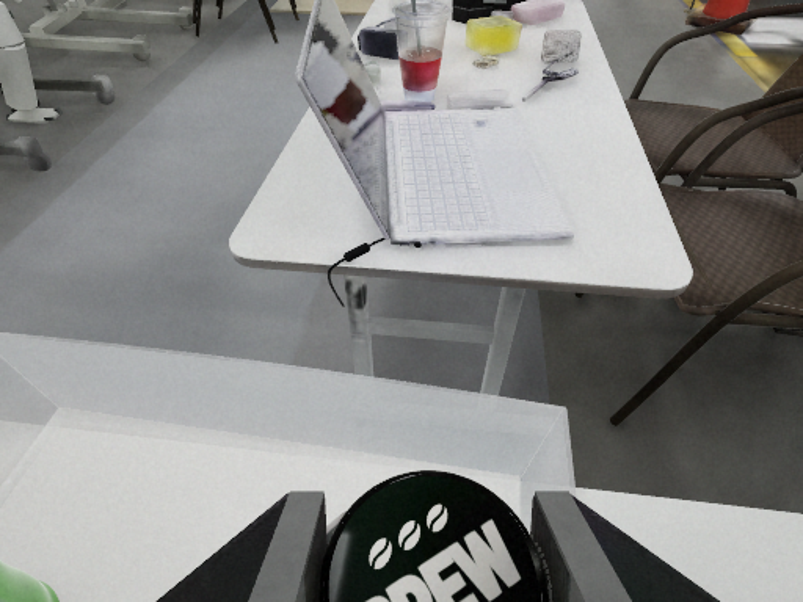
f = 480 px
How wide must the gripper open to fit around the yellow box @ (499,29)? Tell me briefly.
The yellow box @ (499,29): about 8.7 centimeters.
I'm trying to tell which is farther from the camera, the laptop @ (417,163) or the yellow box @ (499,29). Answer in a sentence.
The yellow box is the more distant one.
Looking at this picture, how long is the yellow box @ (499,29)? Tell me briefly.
Probably 12.5 centimeters.
